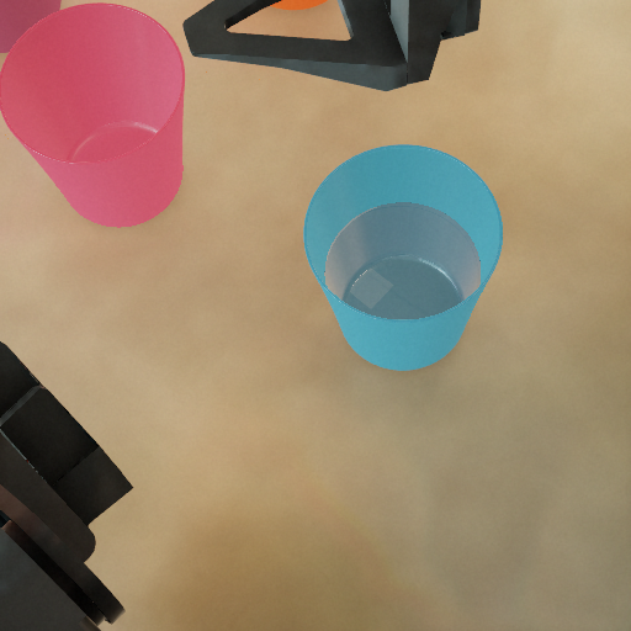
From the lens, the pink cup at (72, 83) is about 70 centimeters away.
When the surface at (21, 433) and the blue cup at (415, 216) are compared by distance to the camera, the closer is the surface at (21, 433).
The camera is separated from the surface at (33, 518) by 38 centimeters.
